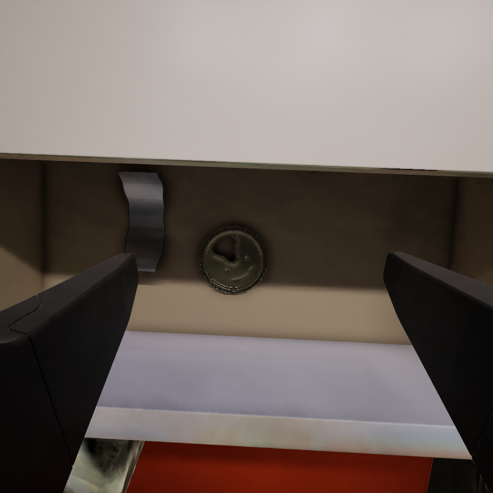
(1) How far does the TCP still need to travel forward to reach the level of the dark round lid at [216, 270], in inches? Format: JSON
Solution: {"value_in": 5.5}
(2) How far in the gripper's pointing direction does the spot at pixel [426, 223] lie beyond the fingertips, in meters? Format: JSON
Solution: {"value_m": 0.147}
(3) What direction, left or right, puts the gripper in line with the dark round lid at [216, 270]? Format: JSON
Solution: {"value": "left"}
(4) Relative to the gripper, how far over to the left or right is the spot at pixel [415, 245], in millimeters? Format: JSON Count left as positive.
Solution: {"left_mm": -133}
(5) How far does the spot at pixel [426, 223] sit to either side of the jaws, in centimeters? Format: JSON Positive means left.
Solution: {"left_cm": -14.0}
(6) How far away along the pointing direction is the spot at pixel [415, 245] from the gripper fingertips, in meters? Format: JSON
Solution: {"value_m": 0.142}
